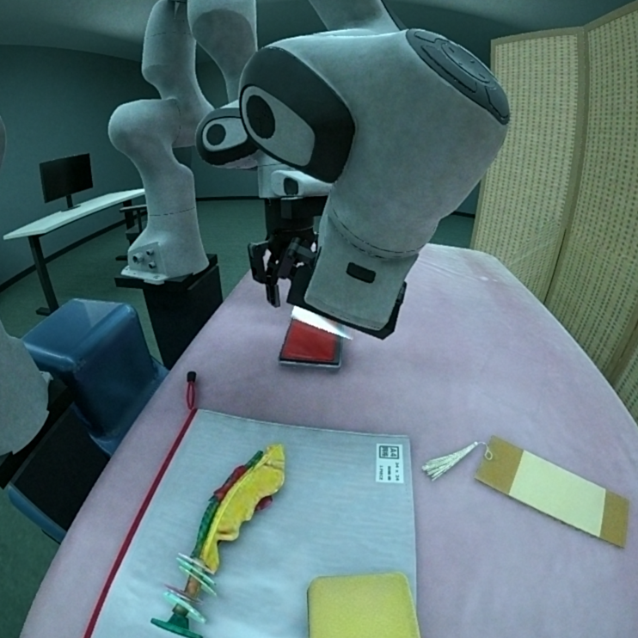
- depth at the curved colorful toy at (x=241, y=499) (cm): 22.0
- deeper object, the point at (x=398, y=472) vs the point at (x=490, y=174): point at (x=490, y=174)
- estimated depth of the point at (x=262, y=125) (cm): 17.5
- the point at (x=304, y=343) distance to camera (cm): 43.6
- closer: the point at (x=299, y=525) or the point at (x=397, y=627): point at (x=397, y=627)
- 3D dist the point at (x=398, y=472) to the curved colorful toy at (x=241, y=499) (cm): 15.1
